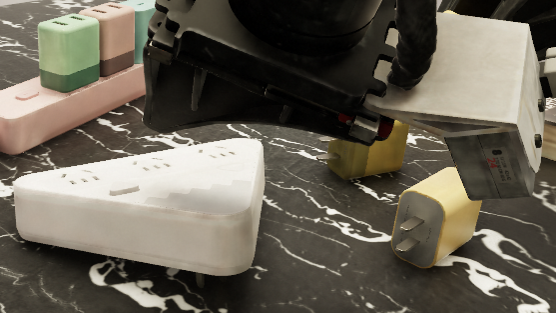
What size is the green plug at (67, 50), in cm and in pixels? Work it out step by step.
True span ≈ 5.5 cm
Endpoints: (67, 15), (69, 91)
Span in pixels = √((69 - 67)² + (91 - 15)²) = 76 px
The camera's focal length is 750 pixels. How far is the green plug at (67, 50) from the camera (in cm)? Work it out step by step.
Depth = focal length · true span / span in pixels = 750 · 5.5 / 76 = 54.3 cm
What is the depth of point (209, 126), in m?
0.559
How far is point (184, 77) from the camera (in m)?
0.328
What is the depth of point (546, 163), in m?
0.529
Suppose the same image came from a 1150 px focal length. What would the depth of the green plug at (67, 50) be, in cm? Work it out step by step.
Depth = focal length · true span / span in pixels = 1150 · 5.5 / 76 = 83.2 cm
